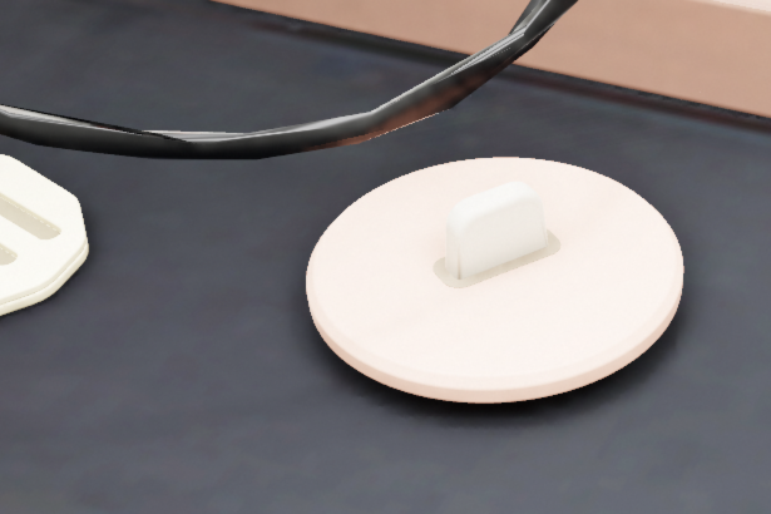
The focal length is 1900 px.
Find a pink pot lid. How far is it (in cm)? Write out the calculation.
Pixel: (440, 267)
Endpoints: (306, 280), (682, 280)
Span in the image = 682 - 306 = 376 px
Physical span ~ 9.7 cm
Distance from the camera = focal length * physical span / span in the image = 1900 * 9.7 / 376 = 49.0 cm
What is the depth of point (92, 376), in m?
0.49
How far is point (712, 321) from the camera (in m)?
0.50
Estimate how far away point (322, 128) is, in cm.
43.0
